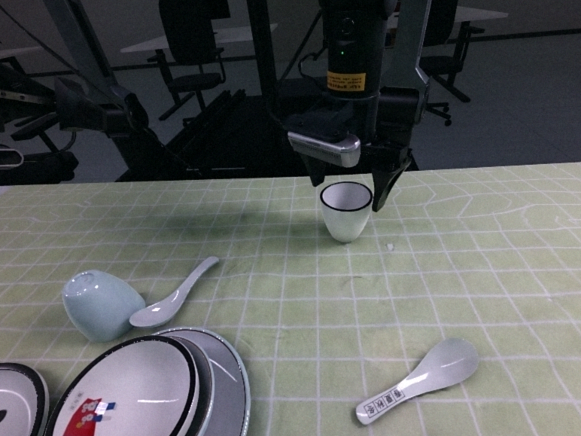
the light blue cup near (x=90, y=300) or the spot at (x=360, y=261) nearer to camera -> the light blue cup near (x=90, y=300)
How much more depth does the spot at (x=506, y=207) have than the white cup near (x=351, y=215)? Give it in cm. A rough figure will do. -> about 8 cm
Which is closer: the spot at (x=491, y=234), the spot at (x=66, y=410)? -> the spot at (x=66, y=410)
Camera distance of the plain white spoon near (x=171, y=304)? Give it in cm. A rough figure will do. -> about 36 cm
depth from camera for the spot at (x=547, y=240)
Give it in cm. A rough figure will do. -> about 38 cm
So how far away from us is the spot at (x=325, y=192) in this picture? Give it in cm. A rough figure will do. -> about 41 cm
